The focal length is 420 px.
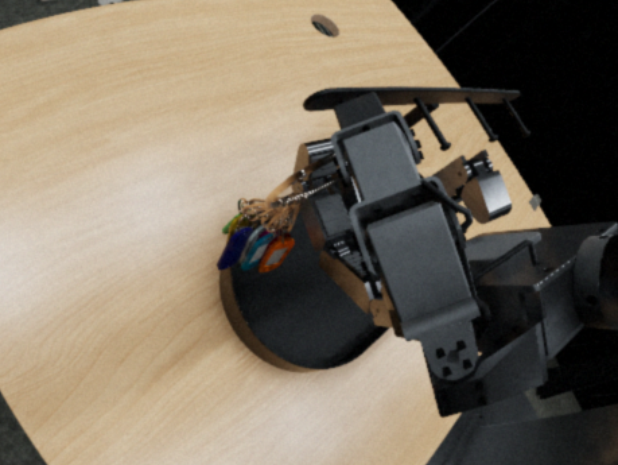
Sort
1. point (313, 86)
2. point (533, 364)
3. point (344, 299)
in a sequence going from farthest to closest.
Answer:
1. point (313, 86)
2. point (344, 299)
3. point (533, 364)

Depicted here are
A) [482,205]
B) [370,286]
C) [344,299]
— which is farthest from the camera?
[344,299]

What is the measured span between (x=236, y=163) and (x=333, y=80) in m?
0.212

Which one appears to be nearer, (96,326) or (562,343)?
(562,343)

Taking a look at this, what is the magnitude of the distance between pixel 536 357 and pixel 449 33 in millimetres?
1704

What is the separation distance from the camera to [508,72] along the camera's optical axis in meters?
1.389

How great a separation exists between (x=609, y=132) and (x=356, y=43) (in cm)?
116.1

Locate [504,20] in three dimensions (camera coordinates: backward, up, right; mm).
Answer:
(-1315, 792, 700)

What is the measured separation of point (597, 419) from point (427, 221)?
0.617 meters

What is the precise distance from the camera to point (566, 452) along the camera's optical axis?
497mm

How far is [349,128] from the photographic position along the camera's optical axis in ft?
0.586

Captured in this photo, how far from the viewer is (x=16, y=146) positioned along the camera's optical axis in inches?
11.71

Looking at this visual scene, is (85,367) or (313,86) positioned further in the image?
(313,86)

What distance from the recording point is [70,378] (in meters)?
0.258

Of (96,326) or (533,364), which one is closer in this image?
(533,364)

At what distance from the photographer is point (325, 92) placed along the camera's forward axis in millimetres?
209

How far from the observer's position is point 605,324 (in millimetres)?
143

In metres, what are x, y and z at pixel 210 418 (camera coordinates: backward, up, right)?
(-0.297, -0.140, -0.077)

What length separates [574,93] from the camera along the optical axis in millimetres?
1233

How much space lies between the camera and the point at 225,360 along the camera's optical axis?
32.3 centimetres

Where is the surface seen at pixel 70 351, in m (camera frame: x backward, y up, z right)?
(-0.266, -0.083, -0.174)

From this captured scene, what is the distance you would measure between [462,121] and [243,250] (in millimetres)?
516

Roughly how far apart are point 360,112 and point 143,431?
0.257m
